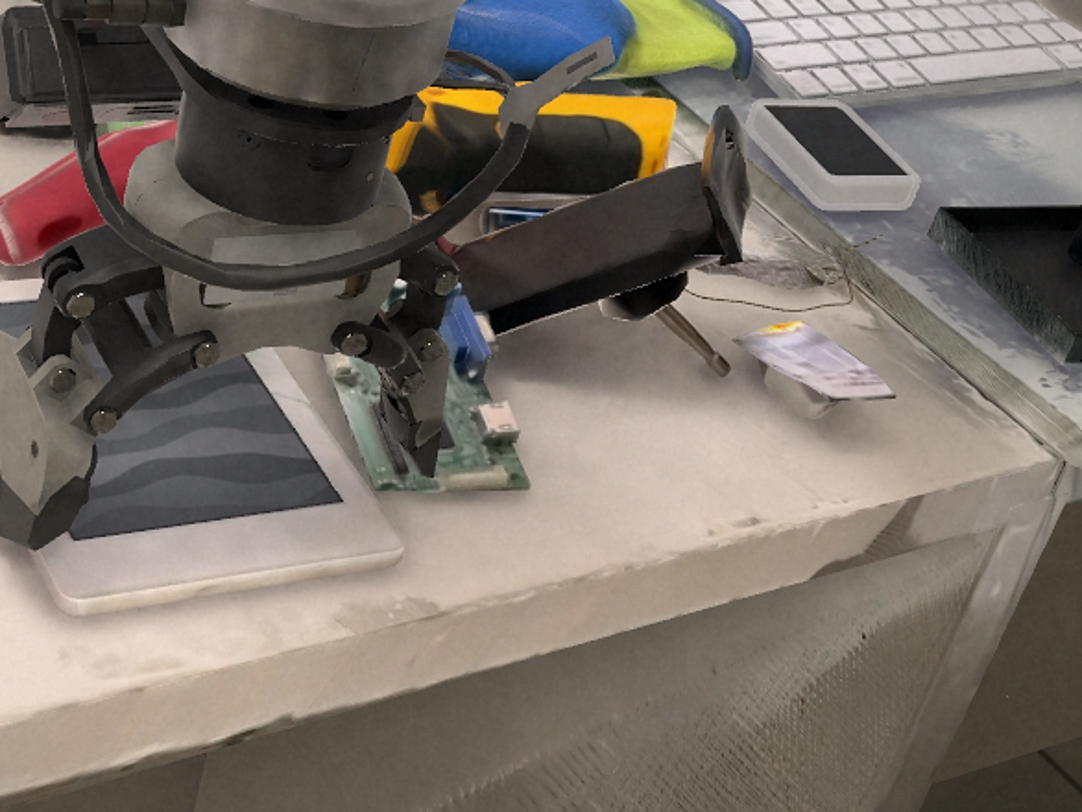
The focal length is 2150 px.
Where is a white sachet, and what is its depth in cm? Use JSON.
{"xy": [789, 355], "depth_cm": 77.6}
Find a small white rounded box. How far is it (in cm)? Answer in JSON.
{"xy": [781, 146], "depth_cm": 90.6}
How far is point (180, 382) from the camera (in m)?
0.707
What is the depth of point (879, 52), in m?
1.009
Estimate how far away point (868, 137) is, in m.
0.924
